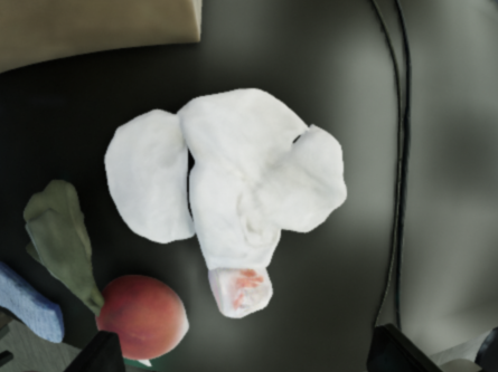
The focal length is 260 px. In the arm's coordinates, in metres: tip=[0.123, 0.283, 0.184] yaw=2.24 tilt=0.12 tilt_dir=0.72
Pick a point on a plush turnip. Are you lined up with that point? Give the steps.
Plush turnip: pixel (165, 321)
Spot straight below the gripper: (240, 250)
Offset right in the picture ≈ -0.059 m
Offset up in the picture ≈ -0.066 m
Picture right, in the arm's axes = (cos(yaw), sin(yaw)) = (cos(2.24), sin(2.24)) = (-0.620, 0.784)
Picture up, in the arm's axes = (-sin(yaw), cos(yaw)) = (-0.784, -0.620)
Move = offset right * picture right + offset up * picture up = -0.059 * (-0.620, 0.784) + (-0.066) * (-0.784, -0.620) = (0.088, -0.005) m
Target = tip + move = (0.123, 0.283) + (0.088, -0.005) = (0.211, 0.278) m
Length of the move = sqrt(0.088^2 + (-0.005)^2) = 0.088 m
Lined up (within 0.02 m)? 0.088 >= 0.02, so no
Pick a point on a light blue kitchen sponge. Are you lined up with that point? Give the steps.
Light blue kitchen sponge: pixel (30, 310)
Spot straight below the gripper: (240, 250)
Offset right in the picture ≈ -0.245 m
Offset up in the picture ≈ -0.118 m
Picture right, in the arm's axes = (cos(yaw), sin(yaw)) = (cos(2.24), sin(2.24)) = (-0.620, 0.784)
Picture up, in the arm's axes = (-sin(yaw), cos(yaw)) = (-0.784, -0.620)
Move = offset right * picture right + offset up * picture up = -0.245 * (-0.620, 0.784) + (-0.118) * (-0.784, -0.620) = (0.244, -0.119) m
Target = tip + move = (0.123, 0.283) + (0.244, -0.119) = (0.367, 0.164) m
Length of the move = sqrt(0.244^2 + (-0.119)^2) = 0.271 m
Lined up (within 0.02 m)? 0.271 >= 0.02, so no
